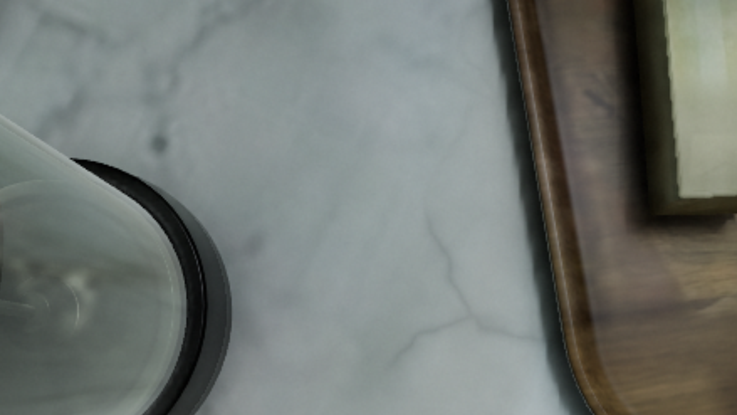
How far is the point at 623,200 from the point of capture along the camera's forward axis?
0.323 meters

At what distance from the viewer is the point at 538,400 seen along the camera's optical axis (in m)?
0.323

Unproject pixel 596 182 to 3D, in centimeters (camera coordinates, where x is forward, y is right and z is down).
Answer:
(32.5, 8.0, -0.9)

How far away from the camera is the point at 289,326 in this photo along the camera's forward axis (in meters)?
0.331

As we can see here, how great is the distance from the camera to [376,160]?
1.116 feet

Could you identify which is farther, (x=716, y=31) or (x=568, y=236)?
(x=568, y=236)

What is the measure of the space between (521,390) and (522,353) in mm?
13

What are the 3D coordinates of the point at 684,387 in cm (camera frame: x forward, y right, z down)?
(31.2, 10.5, 6.0)

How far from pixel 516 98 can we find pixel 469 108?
18 millimetres

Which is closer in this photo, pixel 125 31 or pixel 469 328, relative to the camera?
pixel 469 328

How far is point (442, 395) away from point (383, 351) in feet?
0.083

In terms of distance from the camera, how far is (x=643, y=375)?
313 millimetres

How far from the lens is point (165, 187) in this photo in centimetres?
34.1

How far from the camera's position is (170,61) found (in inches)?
13.77

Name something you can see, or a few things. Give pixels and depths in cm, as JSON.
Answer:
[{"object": "butter", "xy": [719, 78], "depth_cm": 29.2}]

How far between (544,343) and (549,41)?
10.8 cm

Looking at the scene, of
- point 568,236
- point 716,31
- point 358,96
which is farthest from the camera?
point 358,96

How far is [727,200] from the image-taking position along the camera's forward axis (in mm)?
294
